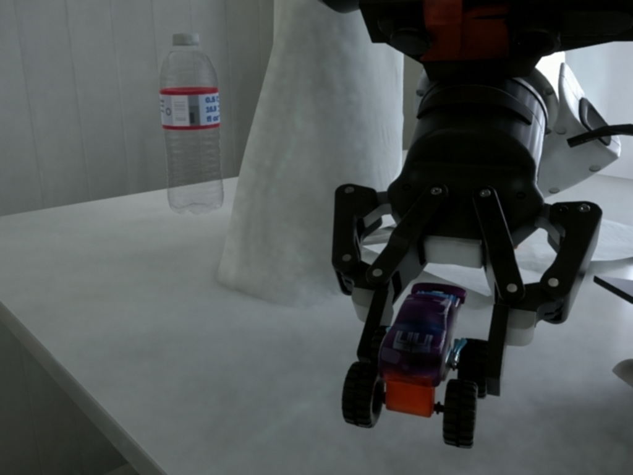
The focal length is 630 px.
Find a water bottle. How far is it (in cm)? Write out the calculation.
Pixel: (190, 70)
Edges: (186, 45), (194, 214)
Apparent span = √((194 − 186)² + (214 − 45)²) = 169 px
Actual span ≈ 18.1 cm
Depth = focal length × actual span ÷ apparent span = 630 × 18.1 ÷ 169 = 67.5 cm
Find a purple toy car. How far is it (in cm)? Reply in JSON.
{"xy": [421, 329], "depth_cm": 25.3}
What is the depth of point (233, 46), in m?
1.378
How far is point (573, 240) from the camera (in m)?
0.299
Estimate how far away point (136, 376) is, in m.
0.367
